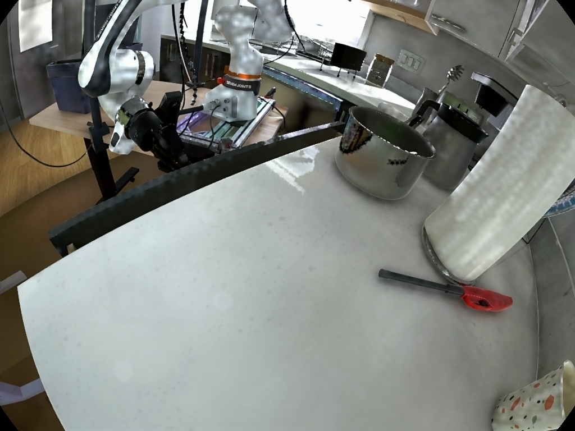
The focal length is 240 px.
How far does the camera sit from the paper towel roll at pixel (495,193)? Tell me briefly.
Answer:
21.1 cm, roughly.
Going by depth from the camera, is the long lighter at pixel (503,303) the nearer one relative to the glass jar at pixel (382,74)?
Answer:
Yes.
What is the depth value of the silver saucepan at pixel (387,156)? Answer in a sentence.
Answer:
Its depth is about 32.1 cm.
